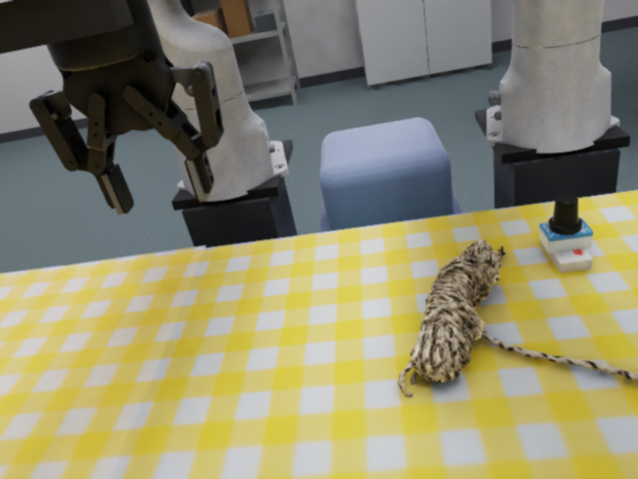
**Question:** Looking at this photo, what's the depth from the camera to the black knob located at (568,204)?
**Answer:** about 501 millimeters

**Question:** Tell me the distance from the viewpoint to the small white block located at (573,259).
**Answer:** about 509 millimeters

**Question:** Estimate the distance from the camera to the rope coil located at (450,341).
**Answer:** about 415 millimeters

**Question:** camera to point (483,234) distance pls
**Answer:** about 594 millimeters

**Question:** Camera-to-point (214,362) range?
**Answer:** about 498 millimeters

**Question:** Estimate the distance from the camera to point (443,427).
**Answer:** about 389 millimeters

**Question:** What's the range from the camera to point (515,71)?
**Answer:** about 730 millimeters

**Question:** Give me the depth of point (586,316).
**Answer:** about 459 millimeters

